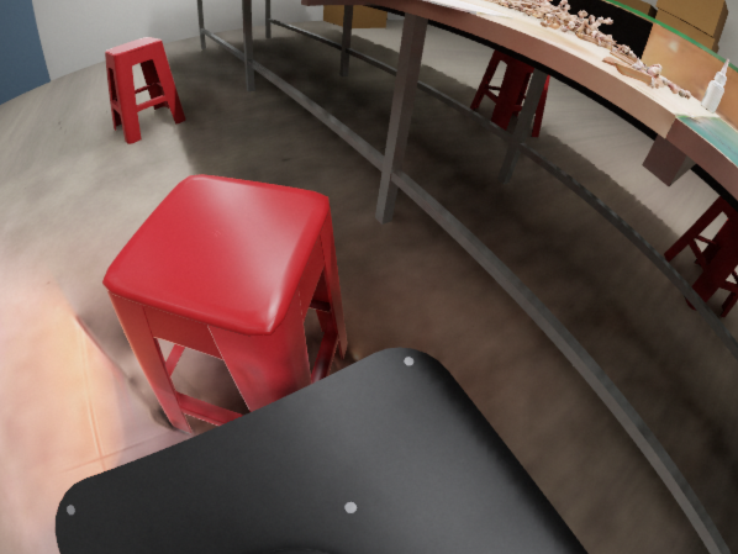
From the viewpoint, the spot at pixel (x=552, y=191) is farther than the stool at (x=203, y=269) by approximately 1.08 meters.
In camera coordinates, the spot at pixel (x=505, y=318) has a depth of 0.98 meters.
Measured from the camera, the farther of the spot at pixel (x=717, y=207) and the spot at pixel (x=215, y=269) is the spot at pixel (x=717, y=207).
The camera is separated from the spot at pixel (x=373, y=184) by 1.33 meters.
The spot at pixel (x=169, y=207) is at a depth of 0.47 meters.
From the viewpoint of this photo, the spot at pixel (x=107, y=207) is 1.11 meters away.
